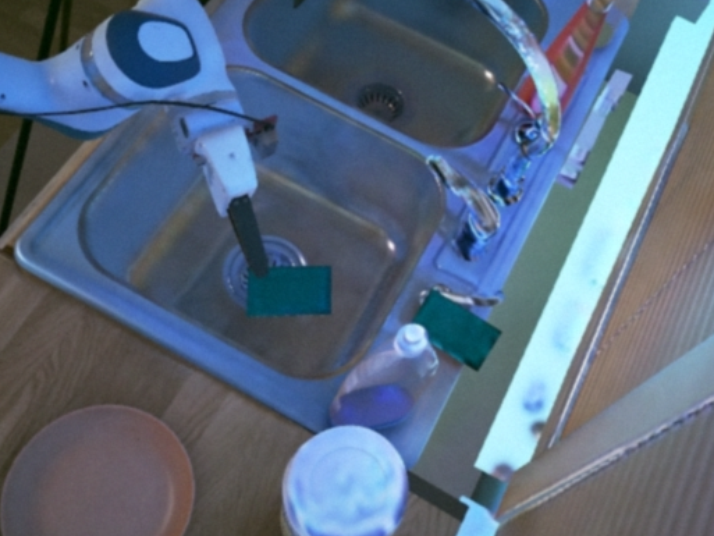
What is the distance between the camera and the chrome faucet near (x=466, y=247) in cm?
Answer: 97.1 cm
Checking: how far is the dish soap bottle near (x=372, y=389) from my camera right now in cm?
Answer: 74.7 cm
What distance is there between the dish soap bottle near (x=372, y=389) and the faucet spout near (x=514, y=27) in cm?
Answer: 41.2 cm
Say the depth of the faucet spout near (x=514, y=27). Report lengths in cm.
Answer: 82.1 cm
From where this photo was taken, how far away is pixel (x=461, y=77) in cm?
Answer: 137.6 cm
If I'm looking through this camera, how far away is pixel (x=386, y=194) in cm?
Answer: 115.4 cm
